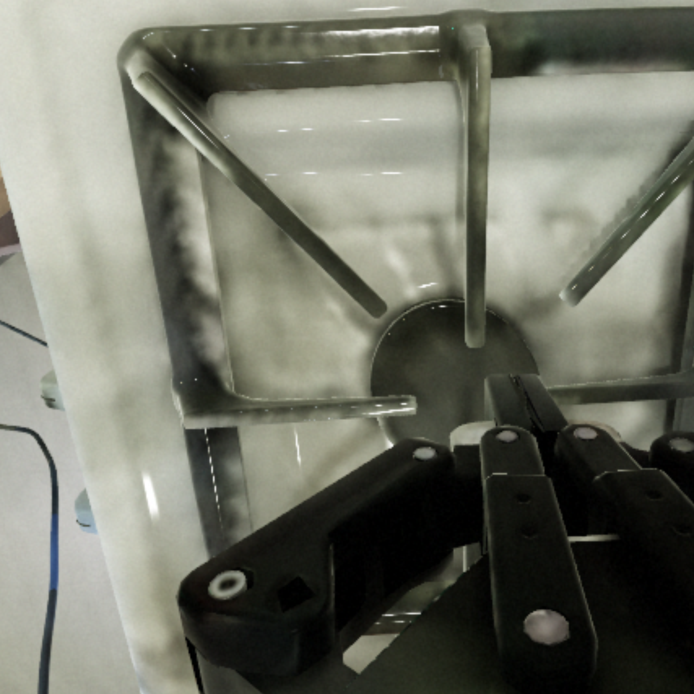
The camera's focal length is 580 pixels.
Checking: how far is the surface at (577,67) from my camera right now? About 19.4 centimeters.
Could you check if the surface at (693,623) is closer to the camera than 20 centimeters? Yes.
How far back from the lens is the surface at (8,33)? About 20.6 centimeters.
